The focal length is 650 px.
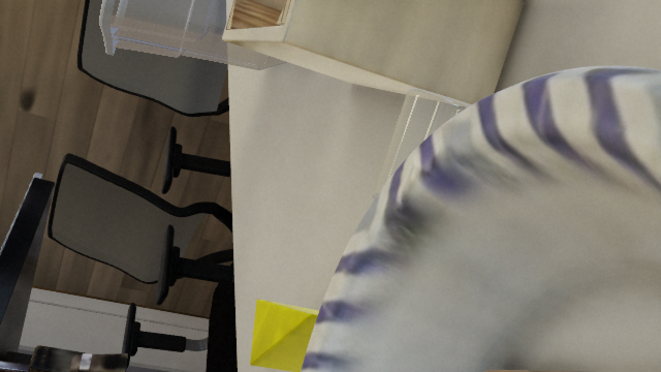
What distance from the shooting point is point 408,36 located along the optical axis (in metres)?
0.173

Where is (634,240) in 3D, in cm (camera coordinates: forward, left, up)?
(10.8, -5.0, -0.9)

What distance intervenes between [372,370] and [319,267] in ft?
0.427

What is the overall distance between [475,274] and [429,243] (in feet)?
0.040

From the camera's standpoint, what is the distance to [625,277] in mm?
119

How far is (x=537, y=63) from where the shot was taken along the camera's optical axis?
0.168 m

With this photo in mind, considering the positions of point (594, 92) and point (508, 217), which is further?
point (508, 217)

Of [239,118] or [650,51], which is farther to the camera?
[239,118]

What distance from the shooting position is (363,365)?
0.155 m

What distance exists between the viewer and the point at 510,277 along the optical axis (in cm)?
13.8

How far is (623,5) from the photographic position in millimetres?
143

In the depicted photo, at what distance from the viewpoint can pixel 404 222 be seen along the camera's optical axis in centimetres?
13.9

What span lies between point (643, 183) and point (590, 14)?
82 millimetres

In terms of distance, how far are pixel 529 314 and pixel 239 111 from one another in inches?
18.25

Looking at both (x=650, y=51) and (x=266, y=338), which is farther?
(x=266, y=338)

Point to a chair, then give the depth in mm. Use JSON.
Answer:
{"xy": [164, 280], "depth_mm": 1761}

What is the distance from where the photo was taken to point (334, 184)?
0.293 m

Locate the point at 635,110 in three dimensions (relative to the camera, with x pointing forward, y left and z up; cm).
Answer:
(8.0, -3.7, 0.9)
